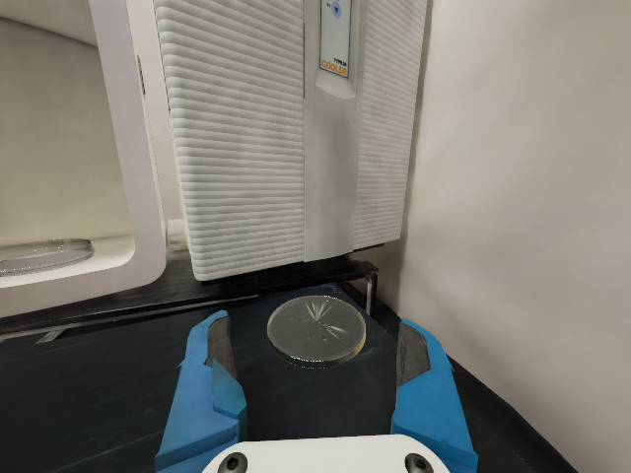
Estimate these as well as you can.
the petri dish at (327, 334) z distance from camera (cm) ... 19.4
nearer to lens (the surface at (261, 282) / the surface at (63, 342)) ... surface at (63, 342)
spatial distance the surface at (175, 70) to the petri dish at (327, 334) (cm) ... 25.7
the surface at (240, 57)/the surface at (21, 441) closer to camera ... surface at (21, 441)
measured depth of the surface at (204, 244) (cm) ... 21.0
